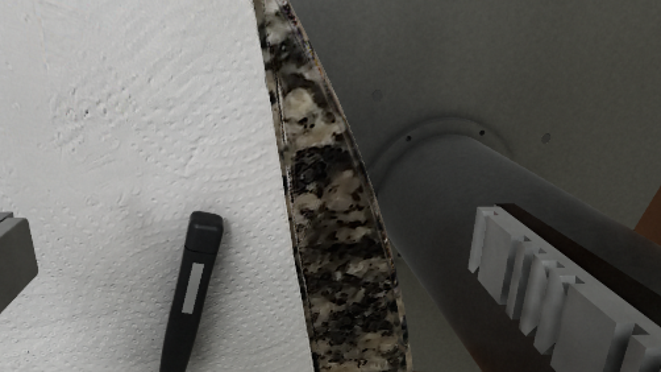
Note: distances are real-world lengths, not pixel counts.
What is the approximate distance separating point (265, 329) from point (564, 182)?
0.58m

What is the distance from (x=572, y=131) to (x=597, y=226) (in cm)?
29.6

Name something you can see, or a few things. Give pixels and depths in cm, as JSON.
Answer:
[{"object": "black screwdriver", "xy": [178, 338], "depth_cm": 13.1}]

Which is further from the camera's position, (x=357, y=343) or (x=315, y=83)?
(x=357, y=343)

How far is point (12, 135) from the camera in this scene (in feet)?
0.36

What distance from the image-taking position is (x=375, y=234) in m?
0.15

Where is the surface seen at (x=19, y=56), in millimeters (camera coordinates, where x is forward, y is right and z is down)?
(102, -73, -31)

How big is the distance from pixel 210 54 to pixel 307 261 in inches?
2.70

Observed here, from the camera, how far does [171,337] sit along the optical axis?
0.13 m

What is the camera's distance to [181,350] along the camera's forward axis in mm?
133

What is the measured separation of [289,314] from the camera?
0.487 ft

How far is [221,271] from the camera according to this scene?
0.448 feet

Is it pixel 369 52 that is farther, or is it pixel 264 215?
pixel 369 52

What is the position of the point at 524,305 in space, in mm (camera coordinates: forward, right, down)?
(68, 27, 17)

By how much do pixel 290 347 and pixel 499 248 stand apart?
0.326ft

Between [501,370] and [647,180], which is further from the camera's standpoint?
[647,180]

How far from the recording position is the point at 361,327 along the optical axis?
16.0 centimetres

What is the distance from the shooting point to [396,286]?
0.16m
